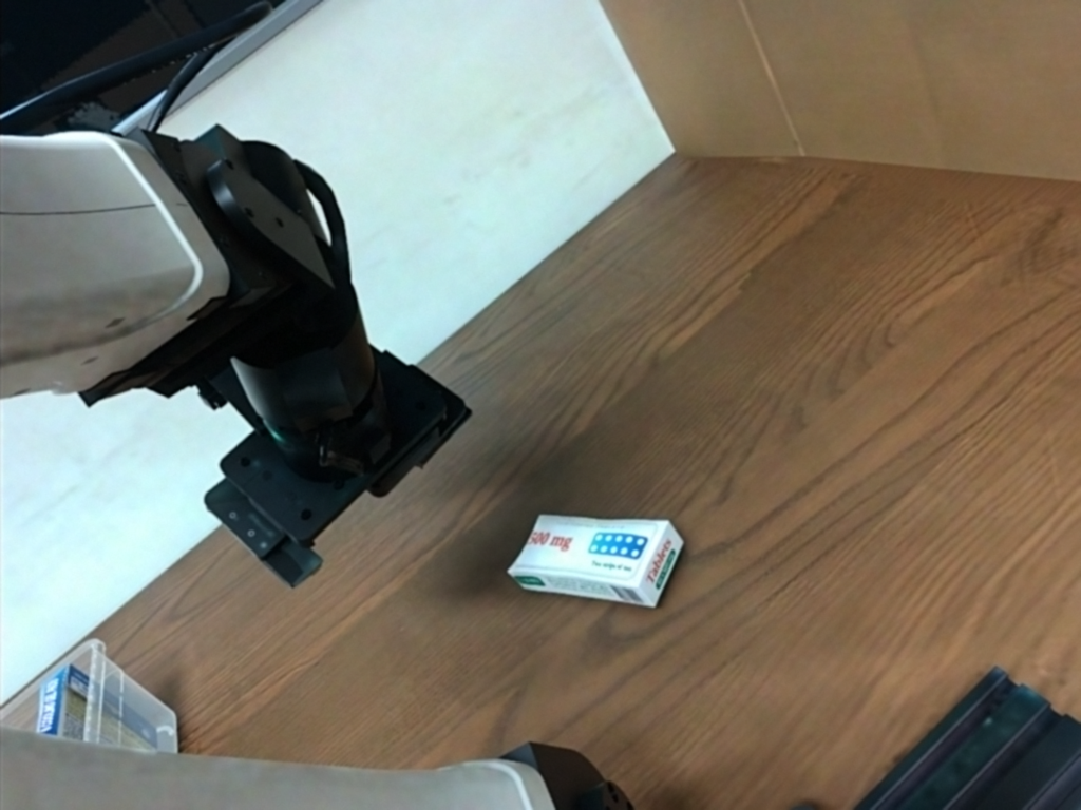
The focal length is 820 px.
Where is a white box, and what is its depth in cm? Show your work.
Pixel: (605, 565)
Opposite edges: (589, 596), (600, 519)
Size in the image = sqrt((600 - 589)^2 + (596 - 519)^2) = 78 px
Actual size: about 5.1 cm
Distance from the camera = focal length * actual size / size in the image = 820 * 5.1 / 78 = 53.6 cm
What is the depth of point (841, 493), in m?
0.507
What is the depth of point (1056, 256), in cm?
55.8
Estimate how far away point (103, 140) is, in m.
0.223
